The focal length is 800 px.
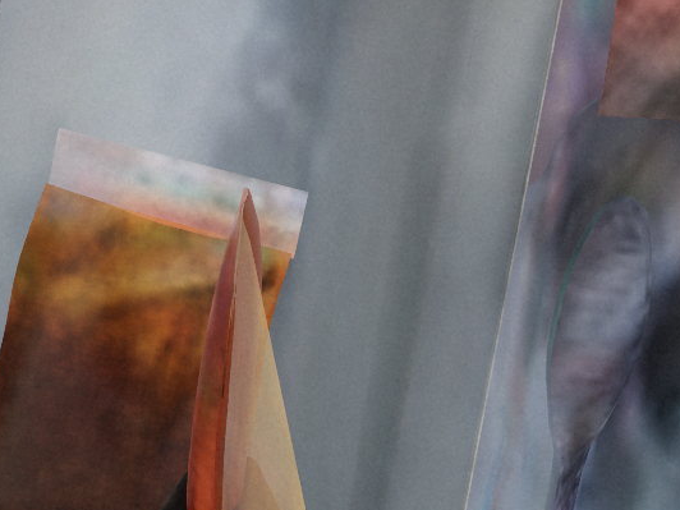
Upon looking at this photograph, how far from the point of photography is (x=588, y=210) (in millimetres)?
152

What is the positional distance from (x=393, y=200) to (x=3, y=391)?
0.101 meters

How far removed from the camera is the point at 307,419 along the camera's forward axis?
0.175m

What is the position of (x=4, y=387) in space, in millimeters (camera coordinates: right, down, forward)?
(-77, 30, 180)

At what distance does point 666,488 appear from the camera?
0.480ft

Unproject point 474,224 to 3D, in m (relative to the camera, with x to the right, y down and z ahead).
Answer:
(0.023, -0.005, 0.137)

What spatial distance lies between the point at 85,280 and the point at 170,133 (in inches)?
1.58

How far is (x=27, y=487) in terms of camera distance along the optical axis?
0.183 m

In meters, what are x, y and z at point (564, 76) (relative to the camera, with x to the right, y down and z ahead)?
(0.045, -0.036, 0.161)

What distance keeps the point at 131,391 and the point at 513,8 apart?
118mm

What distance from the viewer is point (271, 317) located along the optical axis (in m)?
0.196

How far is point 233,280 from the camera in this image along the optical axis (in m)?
0.086

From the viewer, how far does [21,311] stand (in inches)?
7.01

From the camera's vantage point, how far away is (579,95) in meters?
0.161

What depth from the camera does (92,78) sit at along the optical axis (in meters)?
0.181
